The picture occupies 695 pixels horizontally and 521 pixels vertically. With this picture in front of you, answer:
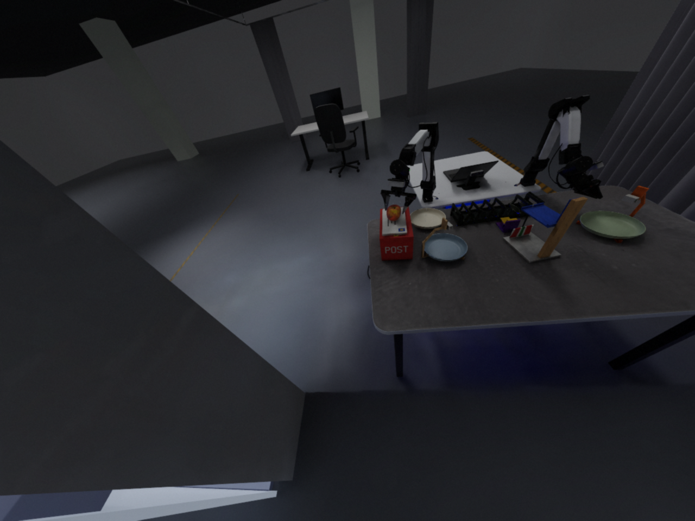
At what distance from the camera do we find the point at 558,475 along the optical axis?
3.031ft

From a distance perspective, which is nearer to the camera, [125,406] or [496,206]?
[125,406]

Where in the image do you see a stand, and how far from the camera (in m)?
[536, 249], 0.900 m

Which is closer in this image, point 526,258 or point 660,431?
point 526,258

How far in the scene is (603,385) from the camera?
110.9cm

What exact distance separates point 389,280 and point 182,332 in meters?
0.76

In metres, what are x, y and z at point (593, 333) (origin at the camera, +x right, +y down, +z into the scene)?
(1.550, 0.460, 1.291)

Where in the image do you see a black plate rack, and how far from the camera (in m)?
(475, 215), 1.146 m

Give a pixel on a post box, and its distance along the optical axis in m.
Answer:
(397, 252), 0.985 m

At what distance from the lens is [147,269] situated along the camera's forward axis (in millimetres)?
517

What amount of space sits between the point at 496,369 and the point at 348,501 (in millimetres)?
1063

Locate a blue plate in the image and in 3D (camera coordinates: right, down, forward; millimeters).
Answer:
(452, 249), at (506, -54, 994)

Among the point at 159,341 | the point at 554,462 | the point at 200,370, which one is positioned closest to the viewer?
the point at 159,341

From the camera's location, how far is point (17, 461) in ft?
1.02

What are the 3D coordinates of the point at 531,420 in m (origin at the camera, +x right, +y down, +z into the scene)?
(0.957, 0.830, 1.065)

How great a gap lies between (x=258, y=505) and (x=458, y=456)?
1.03m

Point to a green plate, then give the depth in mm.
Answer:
[594, 221], 954 mm

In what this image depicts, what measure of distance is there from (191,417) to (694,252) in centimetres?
181.3

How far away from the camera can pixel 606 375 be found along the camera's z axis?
1136 millimetres

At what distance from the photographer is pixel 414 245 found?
1.08m

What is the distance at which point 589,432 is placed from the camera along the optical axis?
39.27 inches

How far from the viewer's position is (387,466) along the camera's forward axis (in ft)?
3.42
